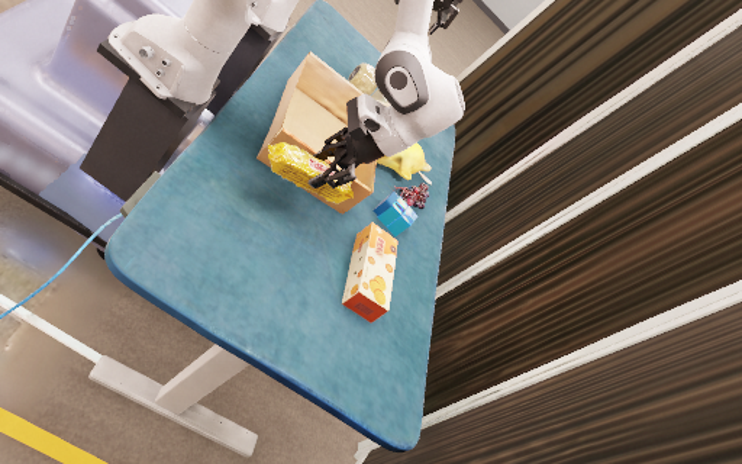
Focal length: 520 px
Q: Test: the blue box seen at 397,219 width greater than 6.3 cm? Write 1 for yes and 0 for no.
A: 1
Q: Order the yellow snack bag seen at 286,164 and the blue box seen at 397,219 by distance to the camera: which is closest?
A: yellow snack bag
